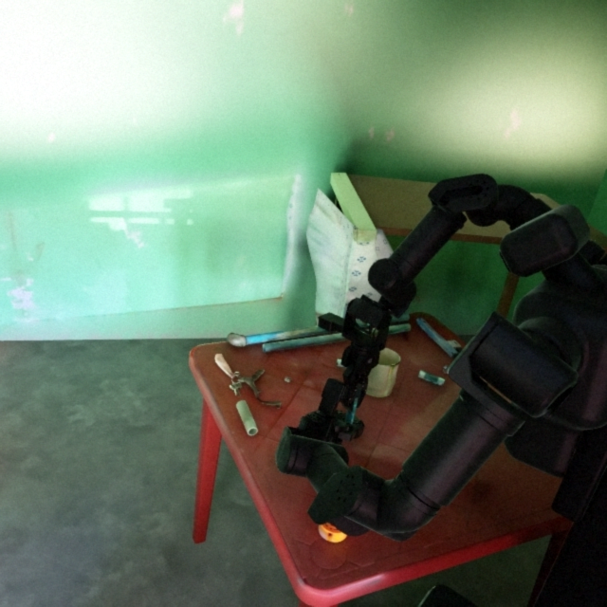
(1) Kindly provide the distance between the long green pipe @ 311,340 and the short pale green pipe @ 250,422. Reply in plain English.
Solution: It comes to 0.44 metres.
(2) Kindly provide the distance between point 435,409 and the blue pipe @ 244,340. Reply in plain English.
Solution: It comes to 0.57 metres.
(3) Kindly provide the distance between point 352,433 and point 377,182. Reply in plain English.
Solution: It comes to 1.37 metres.
(4) Kindly provide the distance between point 402,297 and point 523,194. Reply in plain English.
Solution: It comes to 0.33 metres.
(5) Kindly provide the distance between point 565,415 and point 263,439. Reply in plain English.
Solution: It comes to 0.71 metres.
